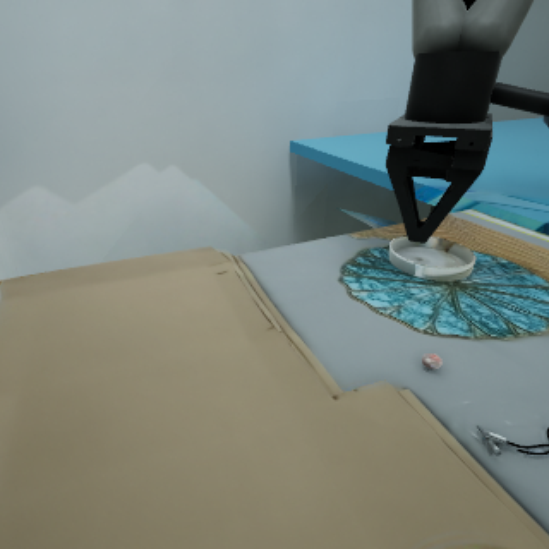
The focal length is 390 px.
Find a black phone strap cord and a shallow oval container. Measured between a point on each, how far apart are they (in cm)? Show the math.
Black phone strap cord: pixel (489, 440), depth ≈ 18.9 cm
Shallow oval container: pixel (433, 261), depth ≈ 35.9 cm
Offset across the image ≈ 10.9 cm
Depth offset = 35.9 - 18.9 = 17.0 cm
Straight-line distance = √(offset across the image² + depth offset²) = √(10.9² + 17.0²) = 20.2 cm
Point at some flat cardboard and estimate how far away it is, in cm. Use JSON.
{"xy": [529, 518], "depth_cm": 15.8}
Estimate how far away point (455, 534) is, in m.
0.149
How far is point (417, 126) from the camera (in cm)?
27.4
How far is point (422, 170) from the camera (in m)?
0.311
